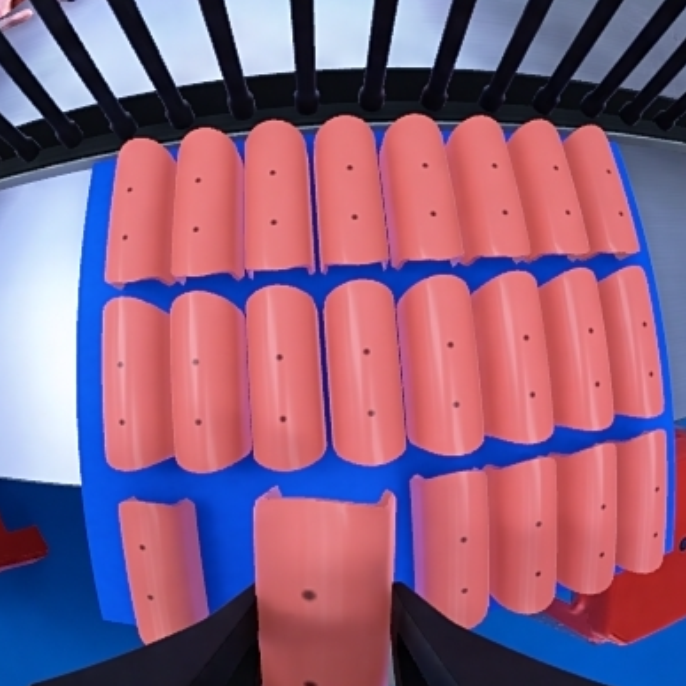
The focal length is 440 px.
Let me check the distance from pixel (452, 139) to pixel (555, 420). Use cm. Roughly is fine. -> 15 cm
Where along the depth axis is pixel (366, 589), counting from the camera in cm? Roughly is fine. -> 8 cm
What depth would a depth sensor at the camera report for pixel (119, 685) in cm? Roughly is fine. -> 4 cm
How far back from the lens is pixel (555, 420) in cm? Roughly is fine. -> 19 cm
